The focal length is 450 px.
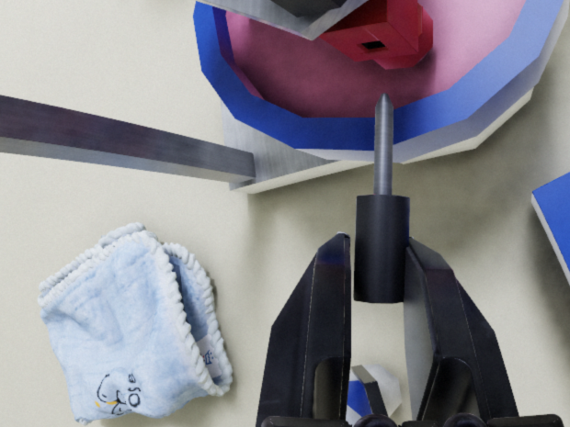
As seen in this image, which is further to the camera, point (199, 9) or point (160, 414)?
point (160, 414)

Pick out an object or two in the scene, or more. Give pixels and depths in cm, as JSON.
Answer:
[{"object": "red octagonal block", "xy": [426, 17], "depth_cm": 13.0}, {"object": "blue folded towel", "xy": [170, 352], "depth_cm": 24.2}, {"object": "pointed rod", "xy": [371, 269], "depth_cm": 10.9}]

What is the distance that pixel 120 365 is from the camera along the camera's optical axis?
0.871ft

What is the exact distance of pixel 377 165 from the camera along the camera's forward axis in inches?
4.57

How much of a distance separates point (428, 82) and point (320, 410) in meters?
0.116

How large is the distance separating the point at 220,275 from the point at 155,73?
0.162 meters

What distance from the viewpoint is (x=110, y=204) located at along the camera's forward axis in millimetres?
343

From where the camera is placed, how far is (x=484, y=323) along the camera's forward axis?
83 mm

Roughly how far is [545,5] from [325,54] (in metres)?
0.084

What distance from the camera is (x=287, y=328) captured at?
0.281 feet

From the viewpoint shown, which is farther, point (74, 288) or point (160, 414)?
point (74, 288)

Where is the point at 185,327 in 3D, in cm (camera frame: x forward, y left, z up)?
(24.4, 5.8, -6.3)

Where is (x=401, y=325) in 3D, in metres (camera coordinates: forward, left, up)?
(0.218, -0.059, -0.058)

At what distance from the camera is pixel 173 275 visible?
0.847 feet

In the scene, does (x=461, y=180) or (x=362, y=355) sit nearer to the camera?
(x=461, y=180)

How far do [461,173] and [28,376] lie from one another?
0.487 m

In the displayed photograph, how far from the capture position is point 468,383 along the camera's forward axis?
67 mm

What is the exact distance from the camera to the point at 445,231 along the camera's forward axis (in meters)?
0.209
